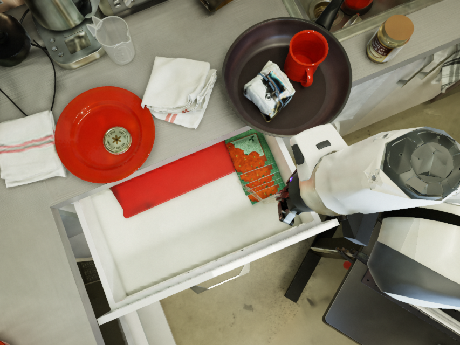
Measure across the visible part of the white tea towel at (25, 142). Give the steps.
Real span: about 17.3 cm
Opposite edges: (20, 118), (35, 181)
Apparent span = sqrt((35 - 20)^2 + (181 - 118)^2) = 65 px
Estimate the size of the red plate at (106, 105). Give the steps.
Real span: about 25.7 cm
Opposite edges: (69, 170), (140, 99)
Apparent span = sqrt((140 - 69)^2 + (170 - 99)^2) = 100 px
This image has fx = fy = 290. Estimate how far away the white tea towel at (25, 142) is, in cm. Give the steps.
Depth = focal length * real span / apparent span = 290 * 17.3 / 65 = 77.2 cm
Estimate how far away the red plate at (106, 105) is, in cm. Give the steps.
Depth = focal length * real span / apparent span = 290 * 25.7 / 100 = 74.5 cm
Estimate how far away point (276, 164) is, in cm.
90.4
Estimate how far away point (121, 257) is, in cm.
89.8
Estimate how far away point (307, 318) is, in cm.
156.7
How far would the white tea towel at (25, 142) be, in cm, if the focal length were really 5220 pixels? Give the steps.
Depth = focal length * real span / apparent span = 5220 * 17.3 / 65 = 1389.3 cm
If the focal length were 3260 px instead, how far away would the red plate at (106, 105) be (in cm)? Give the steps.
Depth = focal length * real span / apparent span = 3260 * 25.7 / 100 = 837.8 cm
